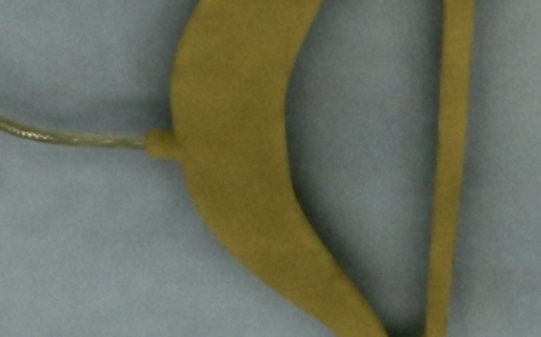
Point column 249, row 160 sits 8.2in from the camera.
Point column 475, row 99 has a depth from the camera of 7.7in.
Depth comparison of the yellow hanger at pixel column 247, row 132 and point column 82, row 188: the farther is point column 82, row 188.
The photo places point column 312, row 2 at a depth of 6.9in.
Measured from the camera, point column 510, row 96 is 7.6in away.
